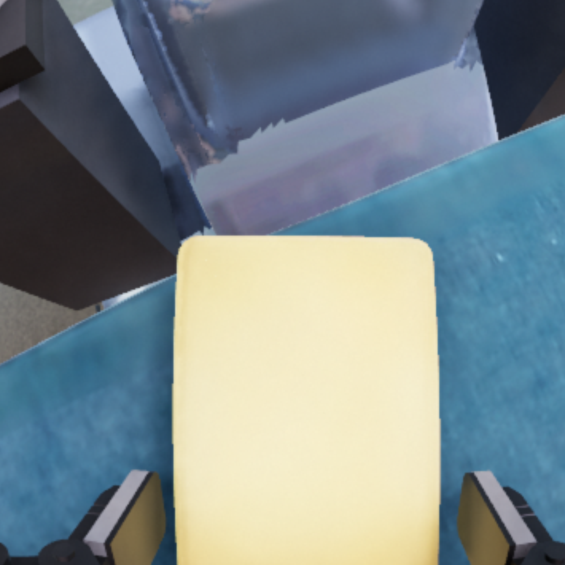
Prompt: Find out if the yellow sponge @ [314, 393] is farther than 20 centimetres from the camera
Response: no

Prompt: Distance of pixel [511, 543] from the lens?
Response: 8.6 centimetres

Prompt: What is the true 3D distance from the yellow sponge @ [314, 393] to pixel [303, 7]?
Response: 18.1 centimetres

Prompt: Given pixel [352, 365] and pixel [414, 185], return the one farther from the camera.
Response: pixel [414, 185]

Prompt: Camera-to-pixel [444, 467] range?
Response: 15.1 centimetres

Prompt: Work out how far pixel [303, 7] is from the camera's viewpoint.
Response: 21.0 centimetres

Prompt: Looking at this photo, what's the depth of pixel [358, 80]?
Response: 29.4 centimetres

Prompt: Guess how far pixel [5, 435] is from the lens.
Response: 16.3 centimetres

